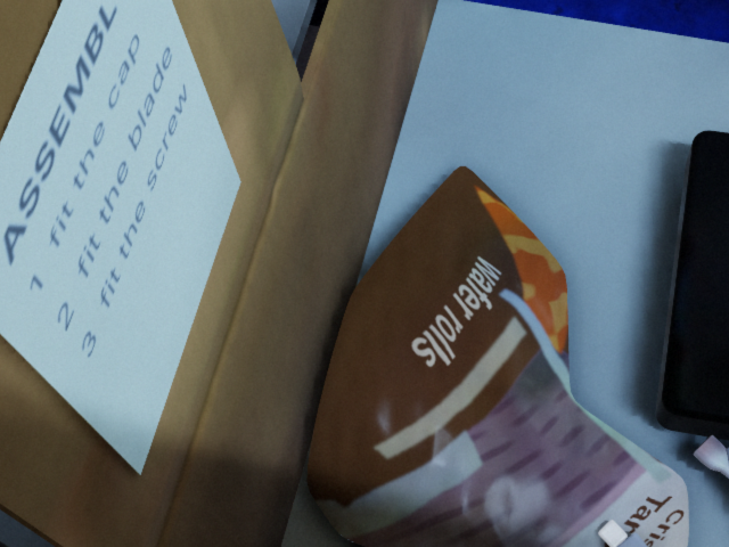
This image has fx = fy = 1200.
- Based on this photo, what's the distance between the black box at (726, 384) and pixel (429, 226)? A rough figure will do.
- Approx. 15 cm
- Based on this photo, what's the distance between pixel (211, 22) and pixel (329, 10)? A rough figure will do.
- Approx. 14 cm
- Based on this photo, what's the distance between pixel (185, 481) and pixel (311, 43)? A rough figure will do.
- Approx. 121 cm
